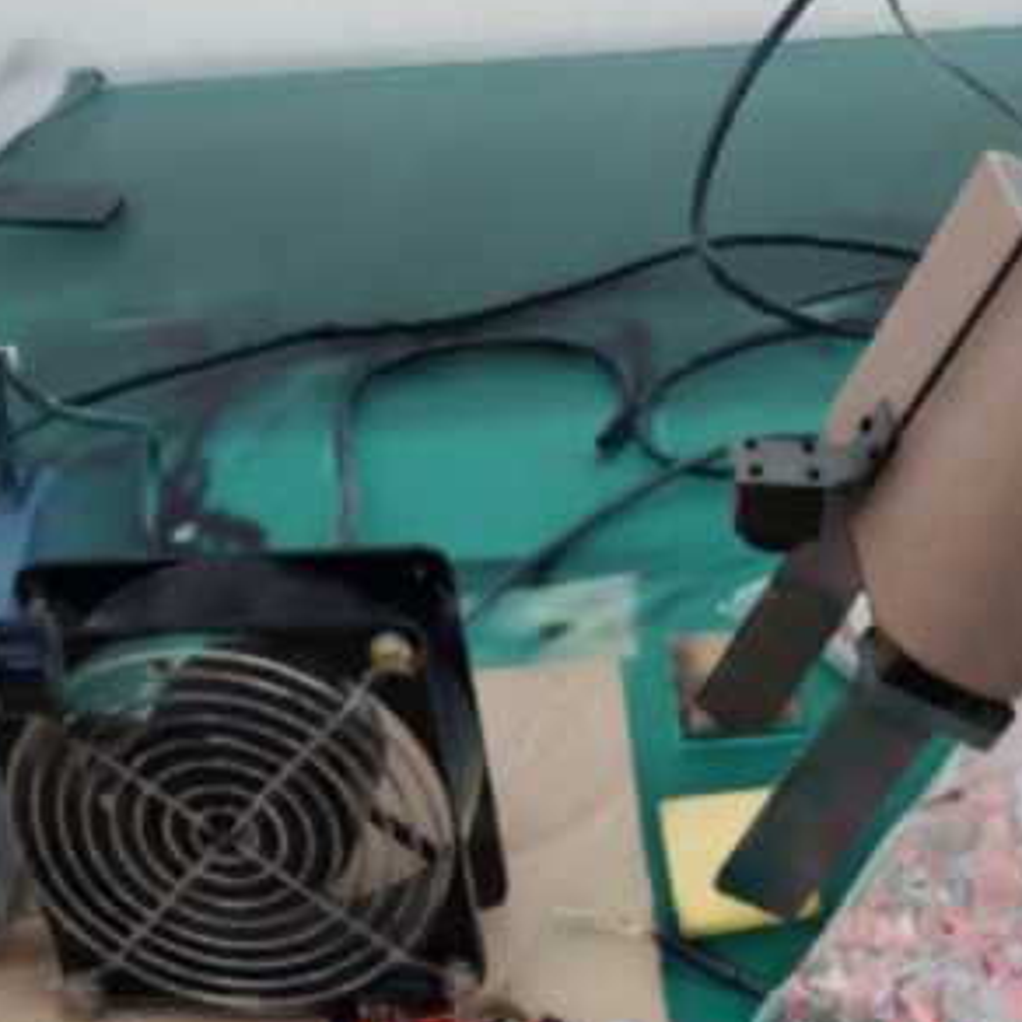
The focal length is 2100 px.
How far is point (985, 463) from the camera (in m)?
0.51
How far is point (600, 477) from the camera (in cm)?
88.0
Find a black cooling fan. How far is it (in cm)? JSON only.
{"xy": [341, 796], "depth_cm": 54.3}
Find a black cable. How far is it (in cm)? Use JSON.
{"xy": [719, 131], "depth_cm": 80.8}
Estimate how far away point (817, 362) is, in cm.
98.1
